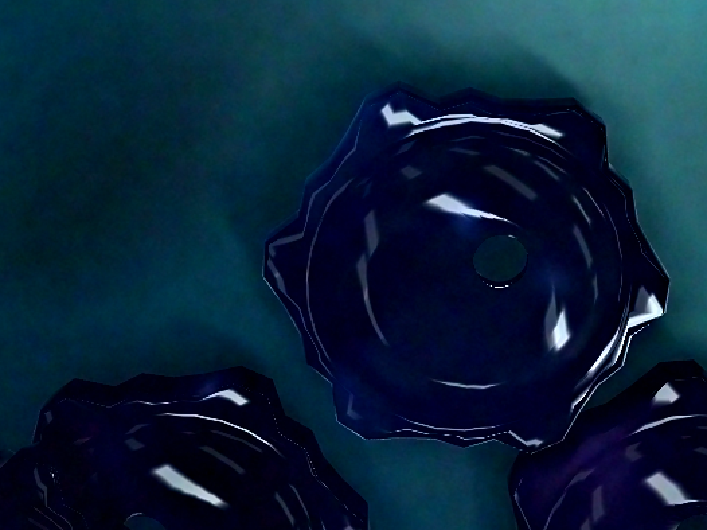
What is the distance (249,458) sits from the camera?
18.5cm

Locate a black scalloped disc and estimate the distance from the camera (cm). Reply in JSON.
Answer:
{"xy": [382, 304], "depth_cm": 17.5}

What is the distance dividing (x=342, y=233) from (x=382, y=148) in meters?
0.011

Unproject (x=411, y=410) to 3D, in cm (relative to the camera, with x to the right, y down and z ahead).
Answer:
(0.7, 1.8, 18.2)

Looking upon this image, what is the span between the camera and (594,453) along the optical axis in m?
0.185

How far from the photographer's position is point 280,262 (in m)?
0.179

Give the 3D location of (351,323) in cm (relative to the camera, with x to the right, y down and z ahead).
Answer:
(0.0, 0.7, 17.7)

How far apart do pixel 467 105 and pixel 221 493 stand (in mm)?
56

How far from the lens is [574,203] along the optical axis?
0.566 ft

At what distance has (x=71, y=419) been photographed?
0.186m

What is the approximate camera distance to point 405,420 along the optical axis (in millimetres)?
184

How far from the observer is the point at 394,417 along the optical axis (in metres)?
0.184

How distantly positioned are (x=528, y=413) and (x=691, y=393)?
20 mm

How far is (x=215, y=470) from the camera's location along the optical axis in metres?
0.183

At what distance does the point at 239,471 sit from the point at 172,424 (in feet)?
0.033
